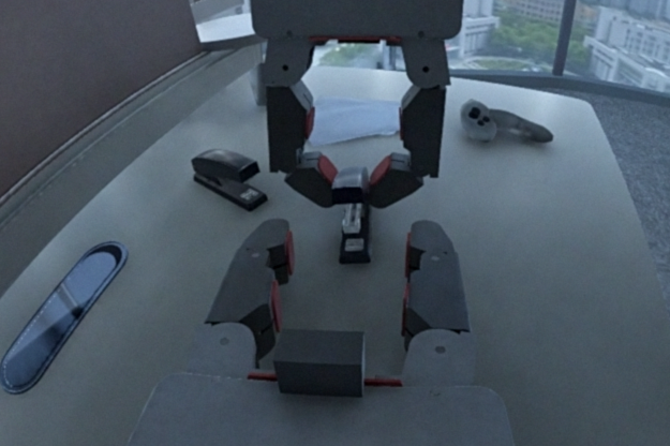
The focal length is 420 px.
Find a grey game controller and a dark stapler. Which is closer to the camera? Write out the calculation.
Grey game controller: pixel (490, 120), depth ≈ 59.2 cm
Dark stapler: pixel (350, 179), depth ≈ 37.5 cm
Depths: 37.5 < 59.2
Answer: dark stapler
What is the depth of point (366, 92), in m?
0.724
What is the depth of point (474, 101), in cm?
61.4
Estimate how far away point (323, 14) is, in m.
0.305
